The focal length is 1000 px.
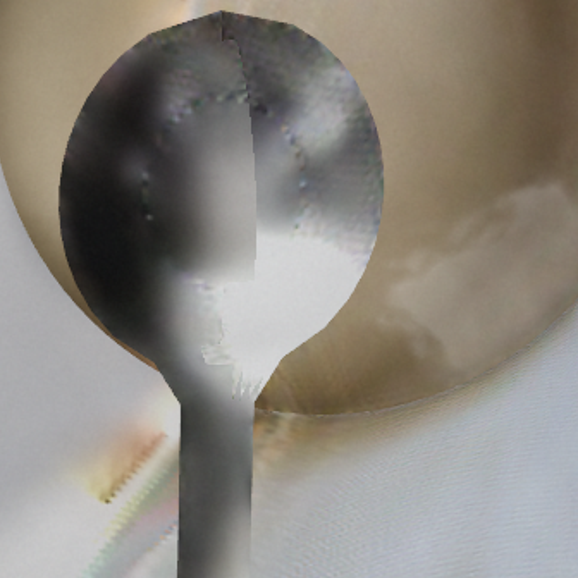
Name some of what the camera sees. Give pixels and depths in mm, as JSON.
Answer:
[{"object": "steel spoon", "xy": [207, 202], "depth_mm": 134}]

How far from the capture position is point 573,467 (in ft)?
0.688

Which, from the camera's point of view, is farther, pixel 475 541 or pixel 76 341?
pixel 76 341

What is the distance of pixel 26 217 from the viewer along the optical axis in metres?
0.243

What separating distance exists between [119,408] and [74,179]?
0.378ft

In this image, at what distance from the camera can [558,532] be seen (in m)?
0.197

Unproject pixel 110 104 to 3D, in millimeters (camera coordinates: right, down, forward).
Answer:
(-24, -25, 135)

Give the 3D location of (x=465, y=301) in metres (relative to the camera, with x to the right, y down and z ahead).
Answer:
(0.044, 0.003, 0.253)

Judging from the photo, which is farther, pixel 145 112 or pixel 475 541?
pixel 475 541

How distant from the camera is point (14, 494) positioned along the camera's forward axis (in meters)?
0.187

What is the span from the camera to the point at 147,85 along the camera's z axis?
138mm

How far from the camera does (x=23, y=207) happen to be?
0.242 meters

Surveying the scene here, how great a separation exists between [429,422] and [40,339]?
9.8cm

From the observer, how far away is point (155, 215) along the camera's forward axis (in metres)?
0.131

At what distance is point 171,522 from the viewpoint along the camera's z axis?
21.0 centimetres

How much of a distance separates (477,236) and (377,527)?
0.248 ft

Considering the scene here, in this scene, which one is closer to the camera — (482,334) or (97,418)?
(97,418)

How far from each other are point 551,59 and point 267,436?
11.3cm
